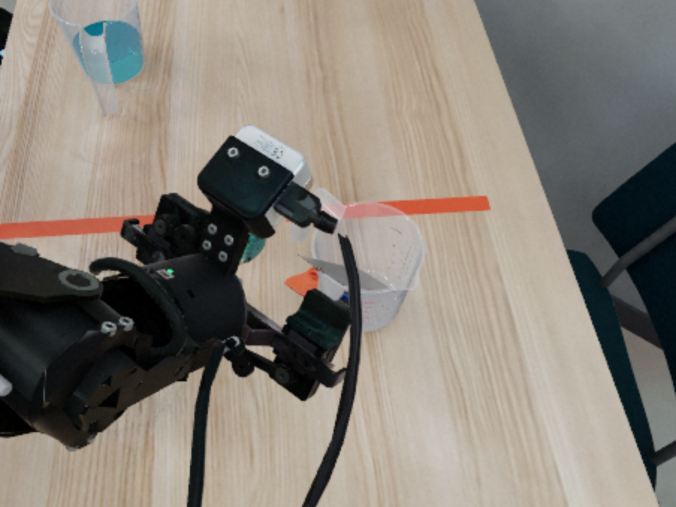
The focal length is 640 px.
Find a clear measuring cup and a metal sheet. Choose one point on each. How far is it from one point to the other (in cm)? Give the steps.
Clear measuring cup: at (94, 8), depth ≈ 73.6 cm
Metal sheet: at (296, 283), depth ≈ 42.1 cm
Difference in the image plane ≈ 41.8 cm
Depth difference = 73.6 - 42.1 = 31.5 cm
Distance = √(difference in the image plane² + depth difference²) = √(41.8² + 31.5²) = 52.3 cm
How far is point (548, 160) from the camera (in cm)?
128.6
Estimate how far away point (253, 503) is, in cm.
50.0
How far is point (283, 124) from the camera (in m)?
0.720
